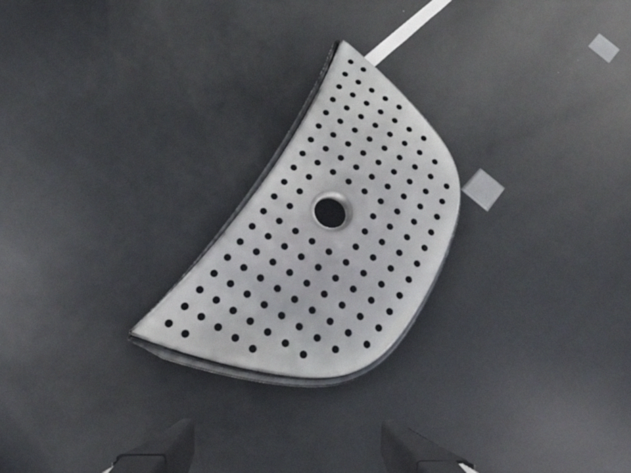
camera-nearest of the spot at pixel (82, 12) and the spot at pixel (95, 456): the spot at pixel (95, 456)
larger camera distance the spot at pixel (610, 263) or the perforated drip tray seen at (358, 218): the spot at pixel (610, 263)
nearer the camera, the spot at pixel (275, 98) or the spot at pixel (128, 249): the spot at pixel (128, 249)
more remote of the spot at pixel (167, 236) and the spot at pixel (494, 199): the spot at pixel (494, 199)
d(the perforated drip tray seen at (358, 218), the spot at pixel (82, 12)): 20.7 cm
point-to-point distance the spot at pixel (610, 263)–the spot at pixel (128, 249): 28.0 cm
